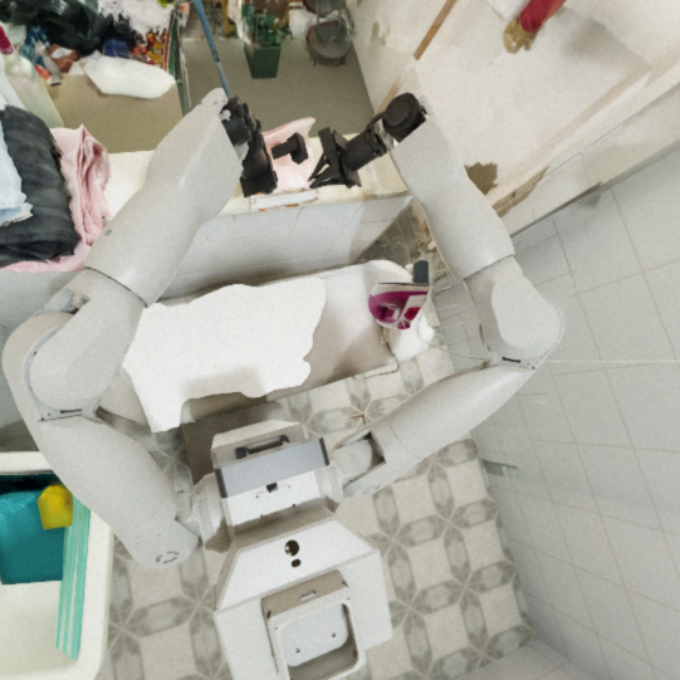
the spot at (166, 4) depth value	118.6 centimetres
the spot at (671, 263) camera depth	134.4 centimetres
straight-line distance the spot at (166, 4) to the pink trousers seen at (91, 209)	104.5 centimetres
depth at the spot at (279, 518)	59.4 centimetres
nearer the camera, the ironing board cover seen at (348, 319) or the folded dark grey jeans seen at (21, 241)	the folded dark grey jeans
